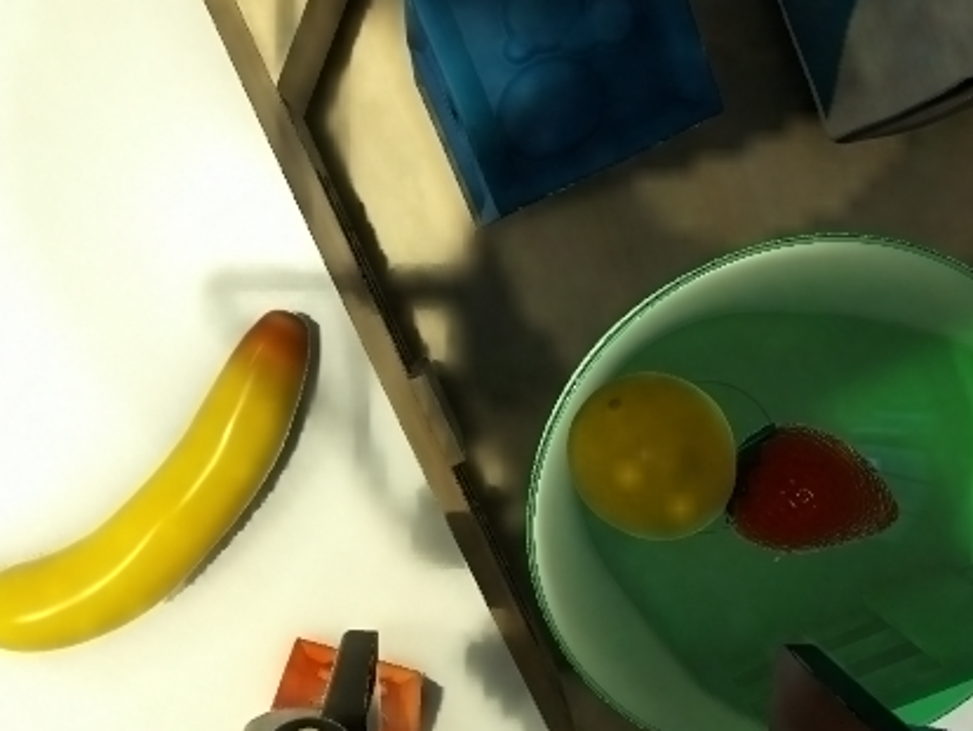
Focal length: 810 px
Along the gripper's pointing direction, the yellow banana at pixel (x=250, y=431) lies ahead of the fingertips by 117 millimeters.
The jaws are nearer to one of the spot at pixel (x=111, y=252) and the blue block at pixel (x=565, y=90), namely the blue block at pixel (x=565, y=90).
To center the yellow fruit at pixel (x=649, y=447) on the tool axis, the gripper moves 39 millimeters to the right and 28 millimeters up.
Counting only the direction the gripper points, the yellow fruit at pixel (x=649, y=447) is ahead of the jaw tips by 86 millimeters.
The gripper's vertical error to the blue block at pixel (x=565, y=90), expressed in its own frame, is 118 millimeters up.
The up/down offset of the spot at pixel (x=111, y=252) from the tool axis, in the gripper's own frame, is 89 millimeters up.
